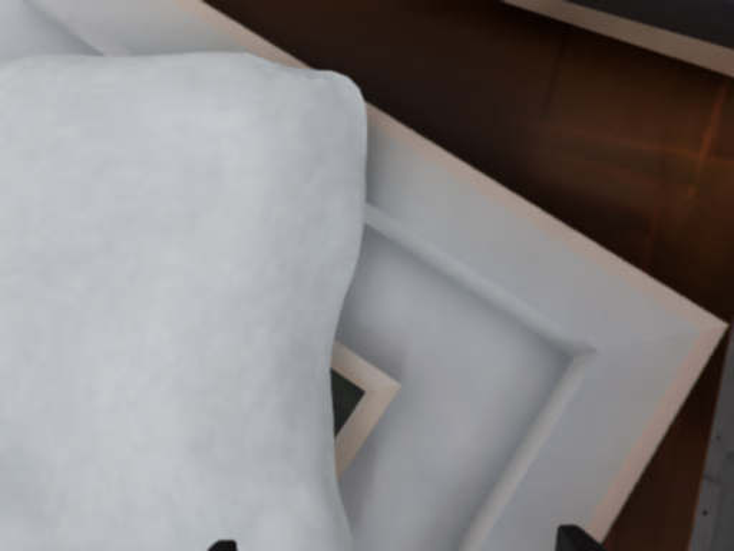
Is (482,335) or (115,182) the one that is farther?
(482,335)

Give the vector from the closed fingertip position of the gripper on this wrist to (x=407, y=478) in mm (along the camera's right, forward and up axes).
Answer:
(6, 59, -5)

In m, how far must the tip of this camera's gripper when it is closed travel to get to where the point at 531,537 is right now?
0.051

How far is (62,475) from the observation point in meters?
0.138

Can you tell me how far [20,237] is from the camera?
14.5cm

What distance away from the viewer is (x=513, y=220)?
0.159 metres

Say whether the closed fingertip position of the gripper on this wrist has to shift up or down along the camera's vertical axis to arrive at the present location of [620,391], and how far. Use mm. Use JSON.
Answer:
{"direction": "up", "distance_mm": 20}

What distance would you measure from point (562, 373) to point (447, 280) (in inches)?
1.48

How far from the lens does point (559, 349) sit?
0.560 feet

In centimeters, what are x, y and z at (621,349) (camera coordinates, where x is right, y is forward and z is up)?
(5.9, 15.3, -1.7)

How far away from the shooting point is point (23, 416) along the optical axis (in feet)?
0.460

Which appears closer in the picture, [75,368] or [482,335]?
[75,368]

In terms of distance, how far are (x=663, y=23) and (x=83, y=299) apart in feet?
0.482

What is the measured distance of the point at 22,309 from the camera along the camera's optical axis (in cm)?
14.2

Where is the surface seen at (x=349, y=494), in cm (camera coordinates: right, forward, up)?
(-0.4, 16.6, -5.5)

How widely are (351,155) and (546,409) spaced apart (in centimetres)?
7.8

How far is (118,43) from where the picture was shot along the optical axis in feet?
0.565

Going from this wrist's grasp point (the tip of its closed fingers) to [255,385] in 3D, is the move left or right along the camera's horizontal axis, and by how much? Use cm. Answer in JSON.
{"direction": "left", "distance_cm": 2.8}

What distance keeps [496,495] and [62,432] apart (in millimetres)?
99

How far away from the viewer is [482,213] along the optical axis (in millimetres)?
160

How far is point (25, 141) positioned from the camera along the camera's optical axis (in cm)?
14.8

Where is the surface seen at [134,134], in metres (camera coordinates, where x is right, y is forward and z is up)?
(-0.052, 0.148, 0.032)

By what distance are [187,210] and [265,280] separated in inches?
1.00

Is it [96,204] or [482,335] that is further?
[482,335]

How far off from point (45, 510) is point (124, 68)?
0.318ft
